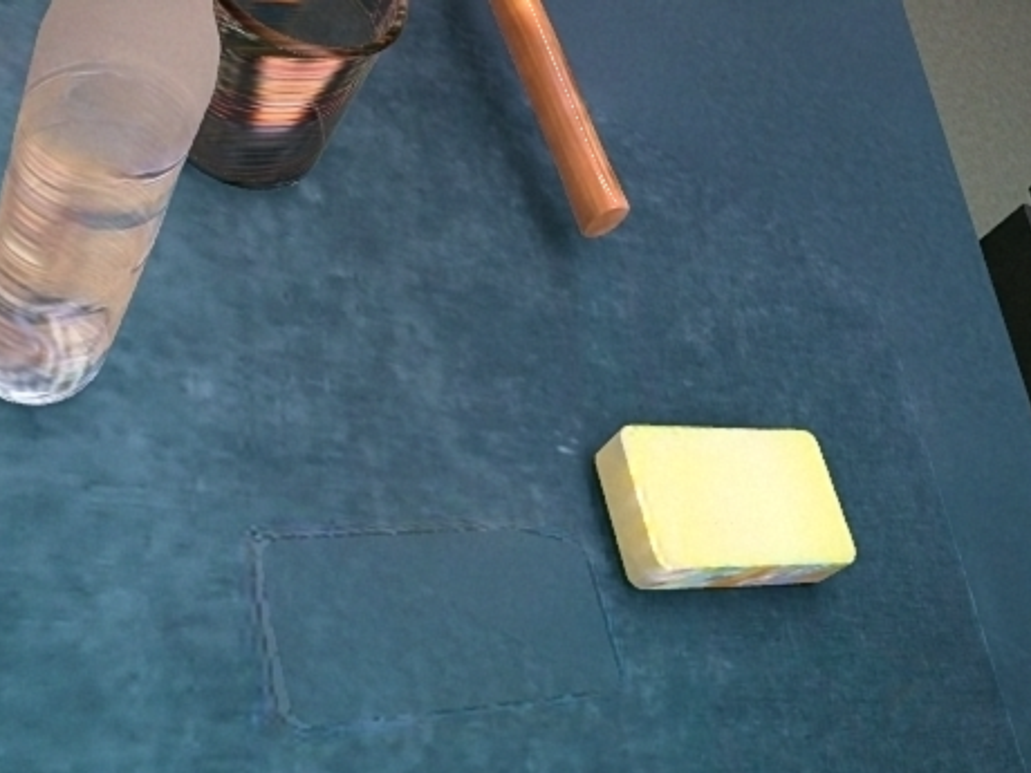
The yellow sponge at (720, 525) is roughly 7.4 cm across.
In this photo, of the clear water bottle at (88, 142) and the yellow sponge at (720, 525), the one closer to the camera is the clear water bottle.
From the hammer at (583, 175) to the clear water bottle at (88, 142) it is 31.8 cm.
